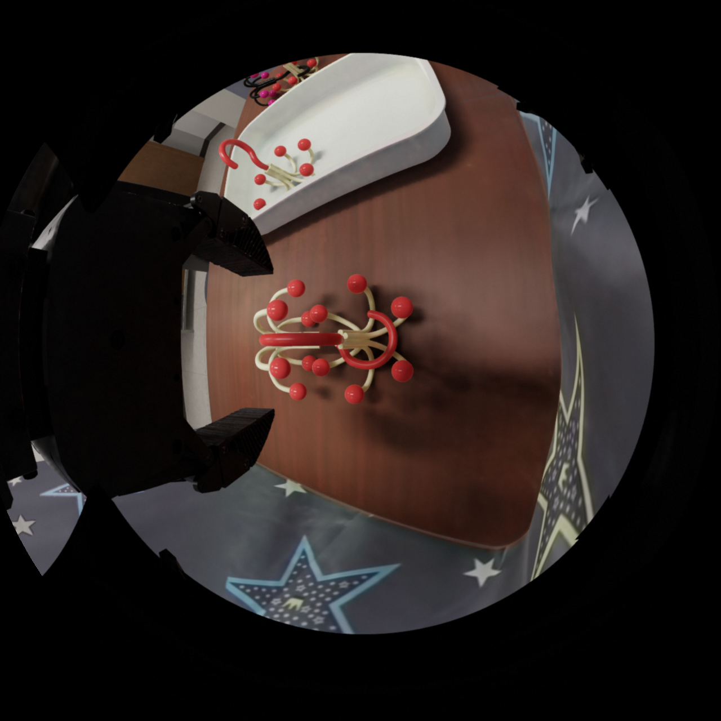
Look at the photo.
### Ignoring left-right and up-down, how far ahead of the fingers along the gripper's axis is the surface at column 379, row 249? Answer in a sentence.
Depth-wise, along the approach, the surface at column 379, row 249 lies in front of the fingers by 9.5 centimetres.

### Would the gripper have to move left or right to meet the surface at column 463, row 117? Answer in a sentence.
To center on the surface at column 463, row 117, the arm must translate right.

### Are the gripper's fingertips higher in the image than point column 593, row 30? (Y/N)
N.

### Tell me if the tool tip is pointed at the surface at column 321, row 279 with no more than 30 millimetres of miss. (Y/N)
N

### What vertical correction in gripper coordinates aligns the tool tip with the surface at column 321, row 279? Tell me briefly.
Shift 7.8 centimetres up.

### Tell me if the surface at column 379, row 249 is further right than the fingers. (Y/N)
Y

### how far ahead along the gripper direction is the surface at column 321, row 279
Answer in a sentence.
The surface at column 321, row 279 lies ahead of the gripper tips, along the gripper axis, by 13.2 centimetres.

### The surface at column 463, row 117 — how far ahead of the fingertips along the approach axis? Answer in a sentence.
Moving straight along its axis, the tool tip reaches the level of the surface at column 463, row 117 after 4.0 centimetres.

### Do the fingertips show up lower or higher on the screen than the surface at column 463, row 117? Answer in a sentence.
The fingertips are lower in the 2D image.

